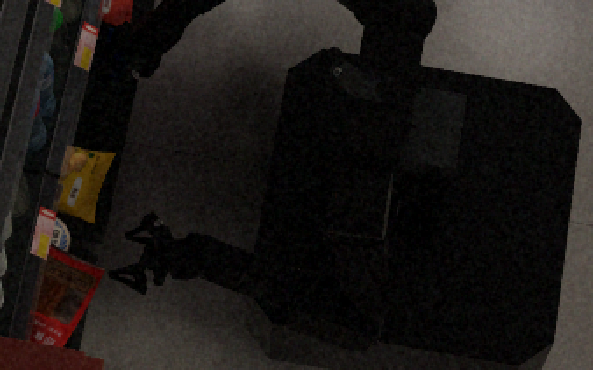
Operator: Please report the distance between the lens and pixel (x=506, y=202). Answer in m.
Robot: 4.65 metres.
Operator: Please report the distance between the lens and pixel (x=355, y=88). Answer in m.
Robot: 4.19 metres.
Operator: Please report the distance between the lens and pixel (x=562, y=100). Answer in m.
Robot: 4.74 metres.
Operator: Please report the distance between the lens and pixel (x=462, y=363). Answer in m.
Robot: 4.55 metres.
